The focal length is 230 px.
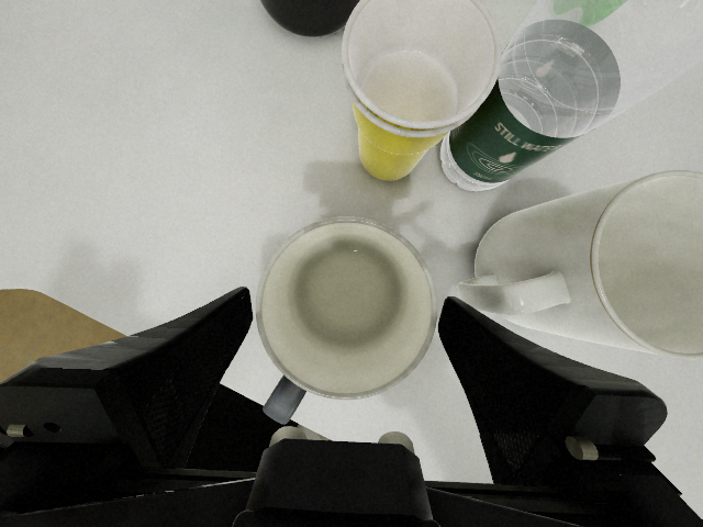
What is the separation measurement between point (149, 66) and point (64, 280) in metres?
0.191

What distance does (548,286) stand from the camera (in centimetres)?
11.1

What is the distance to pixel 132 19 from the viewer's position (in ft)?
0.642

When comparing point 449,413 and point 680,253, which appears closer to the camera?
point 680,253

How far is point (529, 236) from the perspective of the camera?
13.4cm

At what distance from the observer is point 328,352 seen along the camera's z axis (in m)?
0.159

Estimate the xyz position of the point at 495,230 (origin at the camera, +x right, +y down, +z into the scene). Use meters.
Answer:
(0.108, -0.025, 0.172)

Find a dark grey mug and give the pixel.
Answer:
(339, 298)

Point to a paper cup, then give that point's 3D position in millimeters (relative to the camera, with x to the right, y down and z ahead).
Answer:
(433, 60), at (48, -119, 135)

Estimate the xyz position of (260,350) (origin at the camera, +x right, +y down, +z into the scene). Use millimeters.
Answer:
(-73, 70, 184)

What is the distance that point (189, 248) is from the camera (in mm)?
187

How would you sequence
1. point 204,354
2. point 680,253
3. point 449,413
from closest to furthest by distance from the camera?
point 204,354, point 680,253, point 449,413

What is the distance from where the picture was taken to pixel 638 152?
0.641 ft

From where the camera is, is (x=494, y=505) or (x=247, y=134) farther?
(x=247, y=134)

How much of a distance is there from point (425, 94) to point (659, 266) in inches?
7.08

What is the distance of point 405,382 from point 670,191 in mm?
189

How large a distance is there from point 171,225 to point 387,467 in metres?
0.228

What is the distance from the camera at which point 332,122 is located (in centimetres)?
19.3

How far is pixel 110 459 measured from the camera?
0.052m
